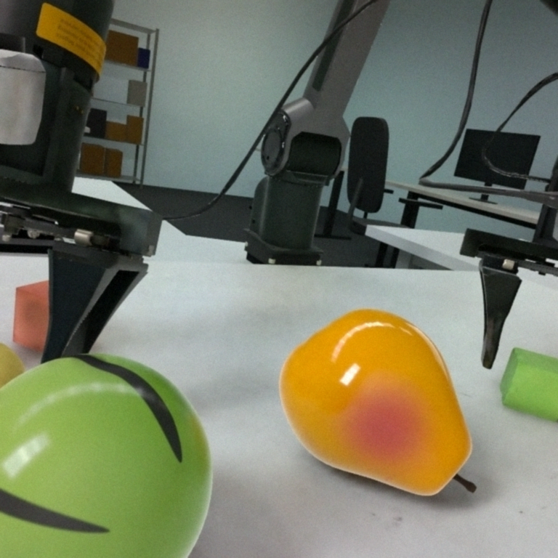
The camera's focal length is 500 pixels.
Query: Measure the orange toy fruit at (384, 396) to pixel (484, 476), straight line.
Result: 0.10 meters.
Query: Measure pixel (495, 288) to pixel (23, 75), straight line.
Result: 0.29 meters.
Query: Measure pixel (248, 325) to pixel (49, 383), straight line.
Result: 0.27 meters.
